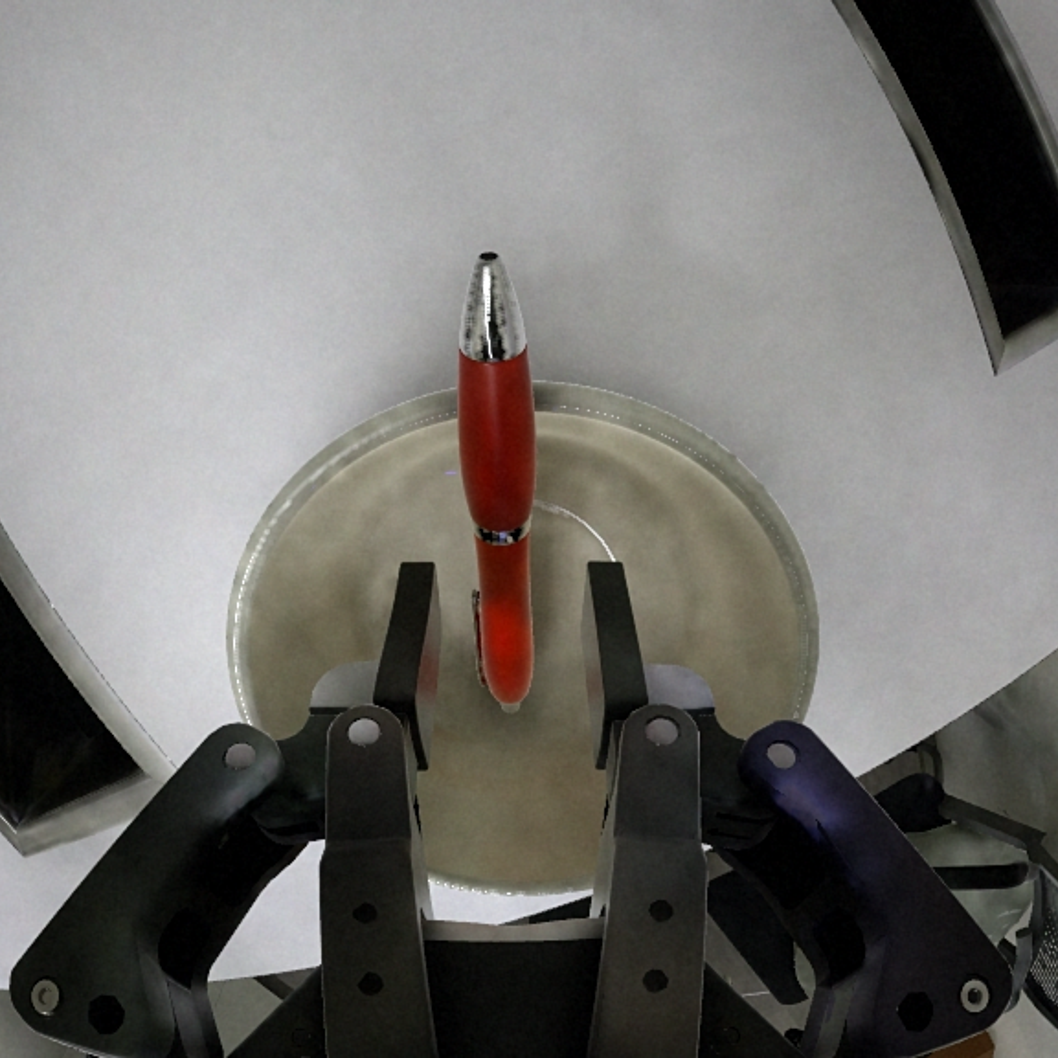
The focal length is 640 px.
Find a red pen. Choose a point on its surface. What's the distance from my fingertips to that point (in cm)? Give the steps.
Where the fingertips would meet: at (512, 596), depth ≈ 13.6 cm
Red pen: at (502, 410), depth ≈ 9.6 cm
Forward = object depth − fingertip depth = 9.6 − 13.6 = -4.0 cm
Right of the fingertips ≈ -0.2 cm
Down from the fingertips ≈ -3.2 cm
Straight-line distance = √(forward² + right² + down²) = √((-4.0)² + (-0.2)² + (-3.2)²) = 5.1 cm
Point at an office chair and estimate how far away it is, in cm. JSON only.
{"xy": [935, 810], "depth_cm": 68.0}
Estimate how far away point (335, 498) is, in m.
0.137
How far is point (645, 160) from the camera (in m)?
0.150
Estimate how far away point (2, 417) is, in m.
0.174
